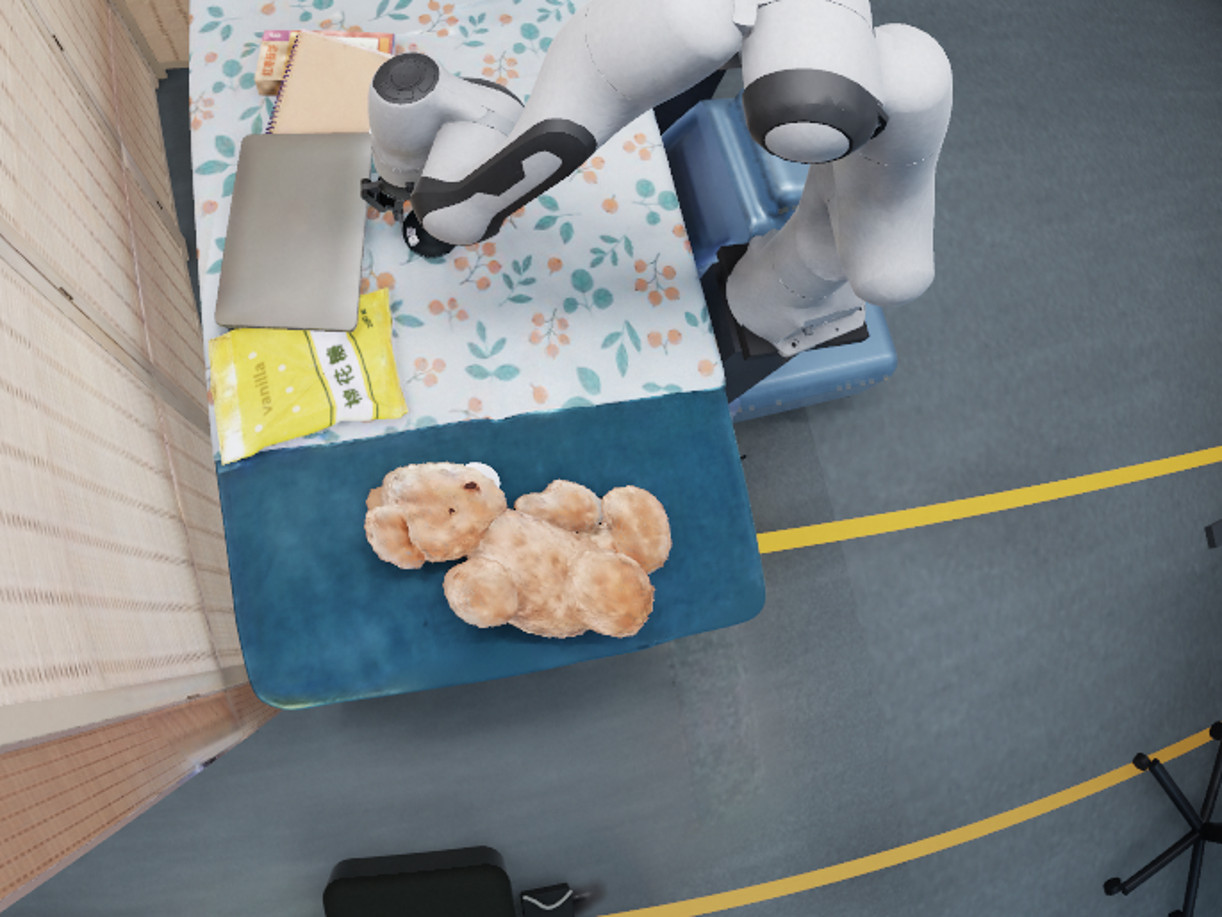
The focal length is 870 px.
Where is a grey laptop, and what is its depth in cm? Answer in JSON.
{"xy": [263, 277], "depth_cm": 115.8}
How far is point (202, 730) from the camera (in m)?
0.95
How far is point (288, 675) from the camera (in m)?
1.08
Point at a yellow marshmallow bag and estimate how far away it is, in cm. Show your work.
Position in the image: (270, 379)
Edges: (214, 400), (393, 352)
Span in pixels = √((393 − 214)² + (400 − 352)²) = 185 px
Actual span ≈ 25.5 cm
Distance = focal length × actual span / span in pixels = 870 × 25.5 / 185 = 119.9 cm
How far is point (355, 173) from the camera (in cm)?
120.0
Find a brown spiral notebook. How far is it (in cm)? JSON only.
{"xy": [313, 100], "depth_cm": 122.0}
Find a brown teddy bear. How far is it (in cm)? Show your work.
Position in the image: (528, 545)
Edges: (364, 527), (652, 571)
Span in pixels = √((652 − 364)² + (571 − 527)²) = 291 px
Actual span ≈ 35.2 cm
Distance = focal length × actual span / span in pixels = 870 × 35.2 / 291 = 105.2 cm
